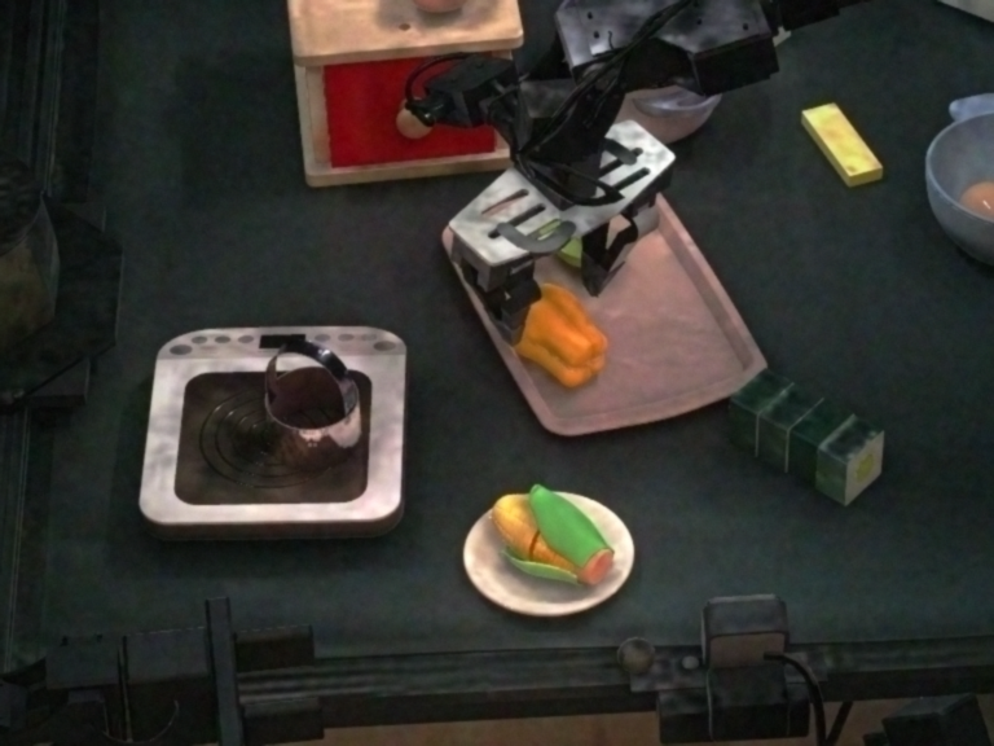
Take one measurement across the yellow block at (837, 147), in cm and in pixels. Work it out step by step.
Actual size: about 2.7 cm
Edge pixels: (826, 156), (857, 133)
Size in the image = sqrt((857 - 826)^2 + (156 - 133)^2) = 39 px
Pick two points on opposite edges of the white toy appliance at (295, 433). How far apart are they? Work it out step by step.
Actual size: about 15.5 cm
Edge pixels: (147, 433), (406, 433)
Size in the image = 406 - 147 = 259 px
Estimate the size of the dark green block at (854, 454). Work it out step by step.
Actual size: about 5.4 cm
Edge pixels: (816, 490), (882, 430)
Size in the image = sqrt((882 - 816)^2 + (490 - 430)^2) = 89 px
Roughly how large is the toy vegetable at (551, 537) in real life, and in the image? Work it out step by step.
Actual size: about 7.7 cm
Edge pixels: (493, 507), (608, 568)
Size in the image = sqrt((608 - 493)^2 + (568 - 507)^2) = 130 px
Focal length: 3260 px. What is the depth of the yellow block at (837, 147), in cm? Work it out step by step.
Distance = focal length * actual size / size in the image = 3260 * 2.7 / 39 = 225.7 cm
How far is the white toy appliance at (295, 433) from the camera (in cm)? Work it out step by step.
Distance = focal length * actual size / size in the image = 3260 * 15.5 / 259 = 195.1 cm
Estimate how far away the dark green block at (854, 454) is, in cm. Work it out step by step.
Distance = focal length * actual size / size in the image = 3260 * 5.4 / 89 = 197.8 cm
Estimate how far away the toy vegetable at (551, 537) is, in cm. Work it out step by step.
Distance = focal length * actual size / size in the image = 3260 * 7.7 / 130 = 193.1 cm
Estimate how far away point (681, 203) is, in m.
2.143
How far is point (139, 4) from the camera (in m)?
2.322
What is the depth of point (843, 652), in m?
1.849
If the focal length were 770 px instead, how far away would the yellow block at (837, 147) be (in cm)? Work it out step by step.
Distance = focal length * actual size / size in the image = 770 * 2.7 / 39 = 53.3 cm
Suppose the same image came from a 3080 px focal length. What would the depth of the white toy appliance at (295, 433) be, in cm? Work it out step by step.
Distance = focal length * actual size / size in the image = 3080 * 15.5 / 259 = 184.3 cm
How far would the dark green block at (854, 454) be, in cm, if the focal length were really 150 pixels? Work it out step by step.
Distance = focal length * actual size / size in the image = 150 * 5.4 / 89 = 9.1 cm
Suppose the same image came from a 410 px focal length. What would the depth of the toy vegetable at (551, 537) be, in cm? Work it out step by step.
Distance = focal length * actual size / size in the image = 410 * 7.7 / 130 = 24.3 cm
